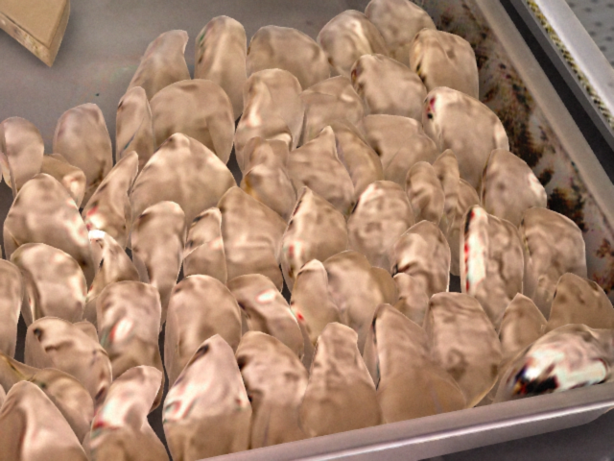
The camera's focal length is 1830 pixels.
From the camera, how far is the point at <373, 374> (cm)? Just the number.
75.0

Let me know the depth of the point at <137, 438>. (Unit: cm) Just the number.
71.7

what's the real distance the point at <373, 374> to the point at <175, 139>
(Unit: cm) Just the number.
15.2

